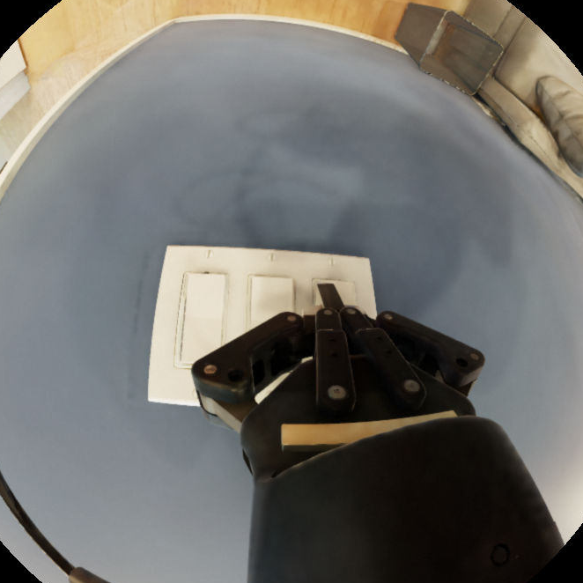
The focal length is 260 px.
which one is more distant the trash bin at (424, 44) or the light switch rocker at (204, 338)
the trash bin
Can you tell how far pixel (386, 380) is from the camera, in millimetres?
79 mm
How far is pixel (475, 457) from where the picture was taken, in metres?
0.029 m
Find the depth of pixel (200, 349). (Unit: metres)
0.151 m
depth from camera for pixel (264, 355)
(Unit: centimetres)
10.4 cm
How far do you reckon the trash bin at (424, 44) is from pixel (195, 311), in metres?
0.991 m
